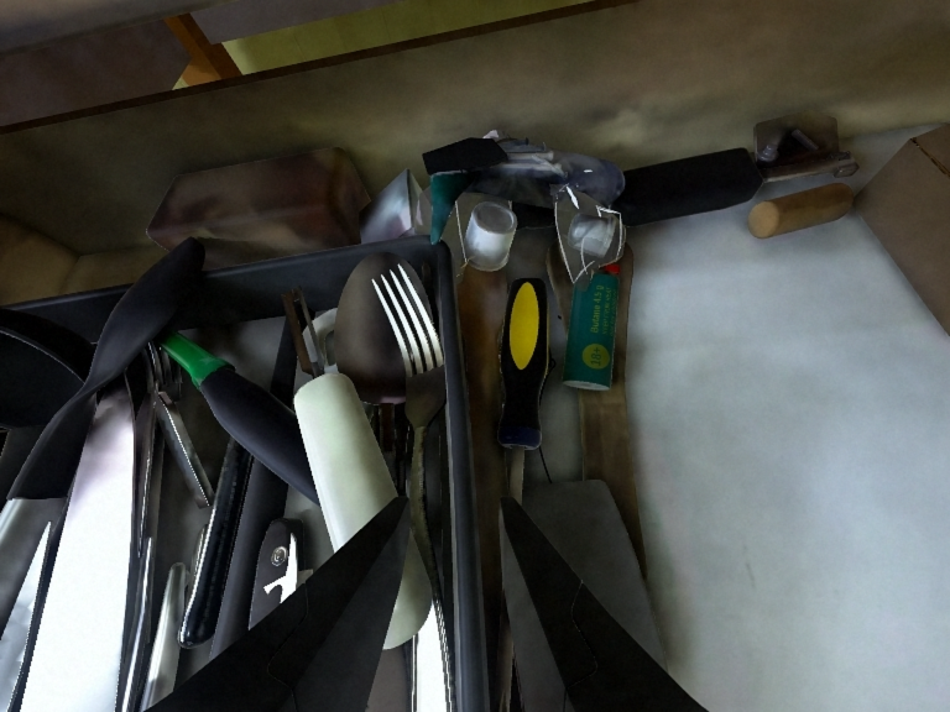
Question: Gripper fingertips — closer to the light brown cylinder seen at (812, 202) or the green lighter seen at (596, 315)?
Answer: green lighter

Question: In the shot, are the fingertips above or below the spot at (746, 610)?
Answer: above

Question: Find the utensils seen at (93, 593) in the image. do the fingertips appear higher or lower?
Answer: higher

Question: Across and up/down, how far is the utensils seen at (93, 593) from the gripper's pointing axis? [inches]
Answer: 6.6 to the left, then 2.8 down

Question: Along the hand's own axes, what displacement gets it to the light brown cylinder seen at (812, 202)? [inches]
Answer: 8.0 to the right, then 4.4 up, then 4.7 forward

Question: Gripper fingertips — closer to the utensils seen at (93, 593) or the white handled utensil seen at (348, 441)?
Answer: white handled utensil

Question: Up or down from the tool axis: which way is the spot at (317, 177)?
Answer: up

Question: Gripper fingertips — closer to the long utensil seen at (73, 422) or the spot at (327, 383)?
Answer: spot at (327, 383)

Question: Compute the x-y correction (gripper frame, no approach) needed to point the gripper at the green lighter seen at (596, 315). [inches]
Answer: 2.9 to the right, then 1.9 up

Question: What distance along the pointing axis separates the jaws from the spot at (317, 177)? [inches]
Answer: 5.5

